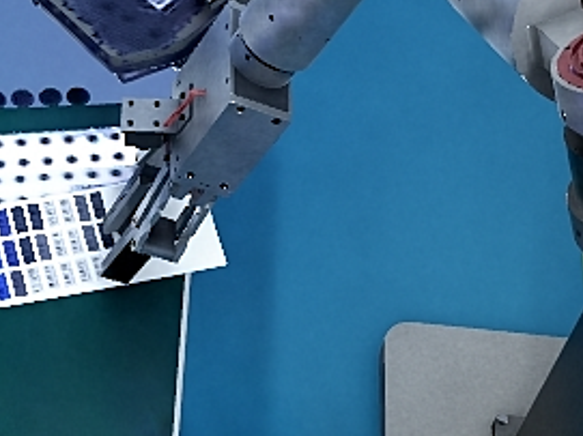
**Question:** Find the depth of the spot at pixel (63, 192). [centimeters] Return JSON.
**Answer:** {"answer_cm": 110.1}

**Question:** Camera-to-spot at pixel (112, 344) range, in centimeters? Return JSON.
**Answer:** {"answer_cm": 103.4}

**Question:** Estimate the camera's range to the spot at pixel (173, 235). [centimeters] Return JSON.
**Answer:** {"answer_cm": 99.7}

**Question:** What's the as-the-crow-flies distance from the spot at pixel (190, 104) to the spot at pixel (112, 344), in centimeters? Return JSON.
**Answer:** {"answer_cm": 18.8}

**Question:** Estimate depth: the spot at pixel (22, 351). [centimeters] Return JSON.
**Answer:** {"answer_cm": 102.1}

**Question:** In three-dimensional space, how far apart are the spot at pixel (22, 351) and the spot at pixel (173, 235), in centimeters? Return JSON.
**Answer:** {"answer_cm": 13.0}

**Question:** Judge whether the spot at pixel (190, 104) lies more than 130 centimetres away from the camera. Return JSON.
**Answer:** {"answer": false}

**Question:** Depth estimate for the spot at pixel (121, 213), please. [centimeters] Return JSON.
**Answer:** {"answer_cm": 105.1}

